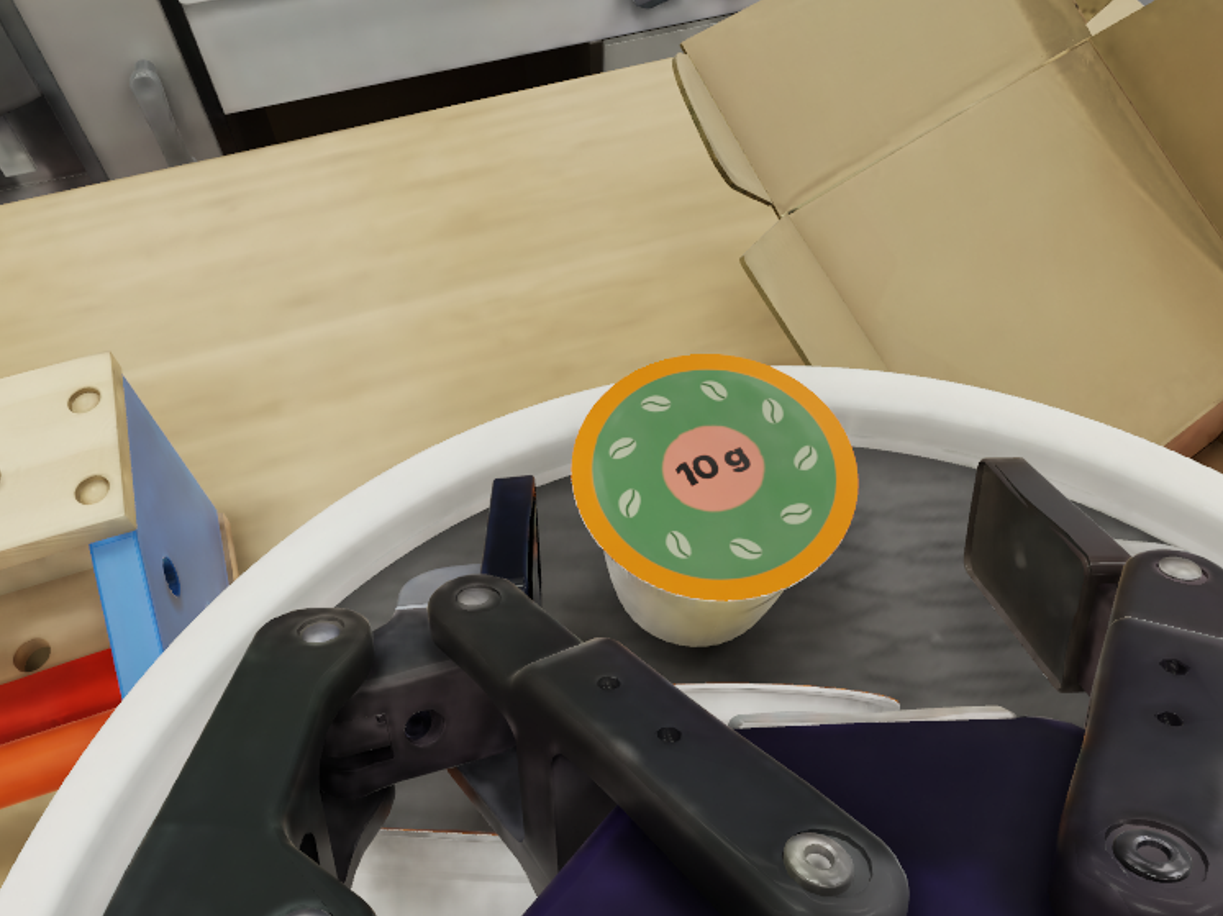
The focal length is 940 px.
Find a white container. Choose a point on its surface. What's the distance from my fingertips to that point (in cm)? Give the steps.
Where the fingertips would meet: at (745, 492), depth ≈ 17.1 cm
White container: at (740, 507), depth ≈ 16.3 cm
Forward = object depth - fingertip depth = 16.3 - 17.1 = -0.8 cm
Right of the fingertips ≈ -0.2 cm
Down from the fingertips ≈ 0.2 cm
Distance = sqrt(forward^2 + right^2 + down^2) = sqrt((-0.8)^2 + (-0.2)^2 + 0.2^2) = 0.8 cm
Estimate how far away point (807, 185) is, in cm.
33.8
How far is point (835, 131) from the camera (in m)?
0.343
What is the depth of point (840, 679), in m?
0.192
